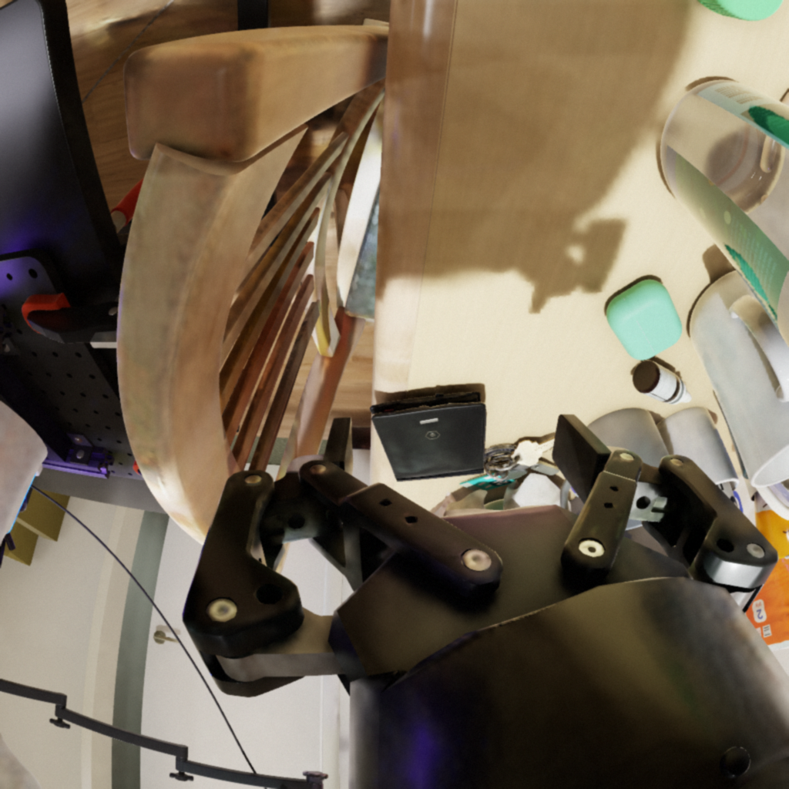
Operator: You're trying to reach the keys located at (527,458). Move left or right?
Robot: Right
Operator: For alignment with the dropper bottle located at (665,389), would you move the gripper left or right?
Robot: Right
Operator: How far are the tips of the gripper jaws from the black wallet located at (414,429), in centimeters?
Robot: 12.5 centimeters
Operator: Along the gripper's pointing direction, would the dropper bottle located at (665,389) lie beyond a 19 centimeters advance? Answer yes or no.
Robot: No
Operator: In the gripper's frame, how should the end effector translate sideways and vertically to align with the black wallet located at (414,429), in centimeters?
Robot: Left: 0.6 centimeters, down: 5.5 centimeters
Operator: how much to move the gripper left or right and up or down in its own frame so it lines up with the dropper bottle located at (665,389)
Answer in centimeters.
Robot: Right: 18.2 centimeters, down: 1.4 centimeters
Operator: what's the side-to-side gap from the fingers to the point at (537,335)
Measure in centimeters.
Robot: Right: 7.2 centimeters
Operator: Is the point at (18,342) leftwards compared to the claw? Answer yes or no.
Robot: Yes
